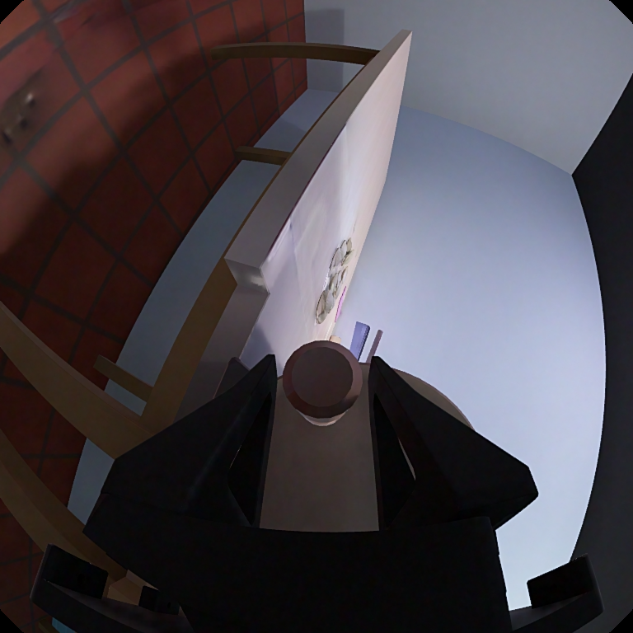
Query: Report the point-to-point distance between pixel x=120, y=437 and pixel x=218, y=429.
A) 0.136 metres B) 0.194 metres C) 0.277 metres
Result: C) 0.277 metres
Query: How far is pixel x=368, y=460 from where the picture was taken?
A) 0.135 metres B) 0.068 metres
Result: A) 0.135 metres
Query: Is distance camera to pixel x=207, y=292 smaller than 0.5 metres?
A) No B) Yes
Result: B) Yes
